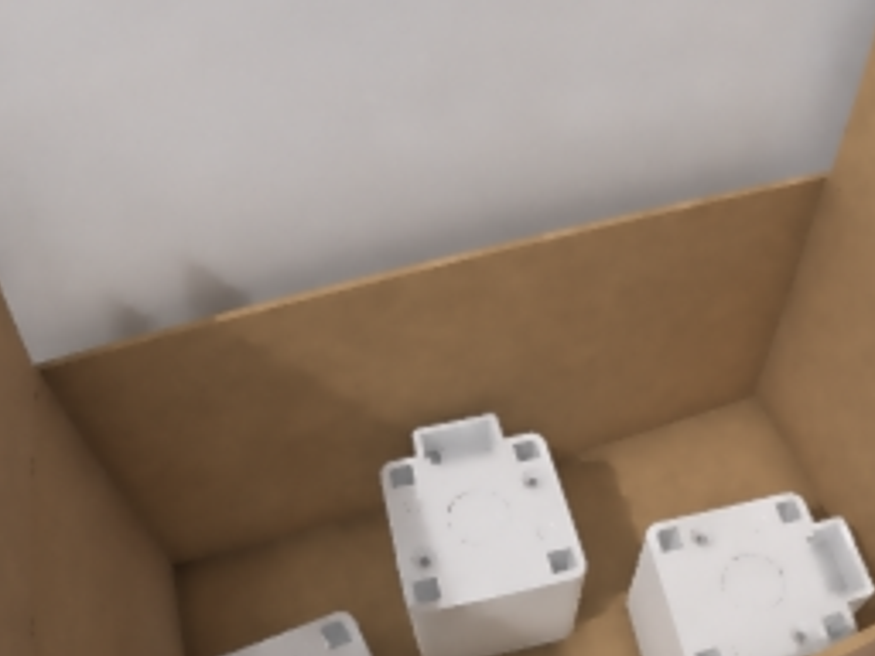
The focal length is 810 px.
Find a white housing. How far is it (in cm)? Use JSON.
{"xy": [452, 544], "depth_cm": 25.0}
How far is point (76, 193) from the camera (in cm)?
20.2
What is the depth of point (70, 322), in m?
0.231
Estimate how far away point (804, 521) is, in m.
0.249
